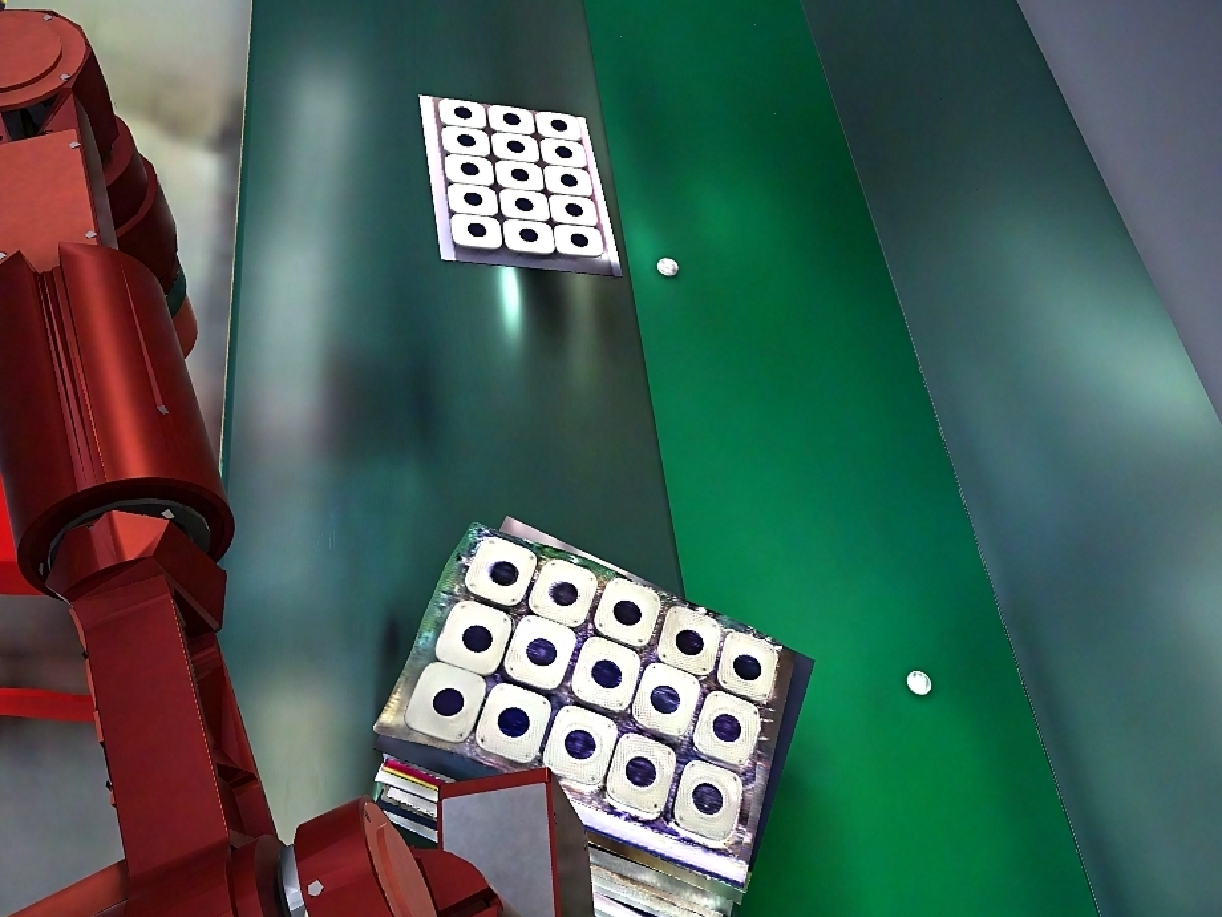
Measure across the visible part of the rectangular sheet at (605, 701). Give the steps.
Real size: about 22.9 cm
Opposite edges: (418, 630), (771, 764)
Size in the image = sqrt((771 - 418)^2 + (764 - 630)^2) = 378 px
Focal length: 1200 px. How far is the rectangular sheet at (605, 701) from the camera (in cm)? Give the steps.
Distance from the camera = focal length * real size / size in the image = 1200 * 22.9 / 378 = 72.7 cm
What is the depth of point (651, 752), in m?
0.705
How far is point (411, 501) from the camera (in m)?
0.929
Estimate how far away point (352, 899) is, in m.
0.271
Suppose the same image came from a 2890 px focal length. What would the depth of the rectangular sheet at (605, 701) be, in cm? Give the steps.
Distance from the camera = focal length * real size / size in the image = 2890 * 22.9 / 378 = 175.1 cm
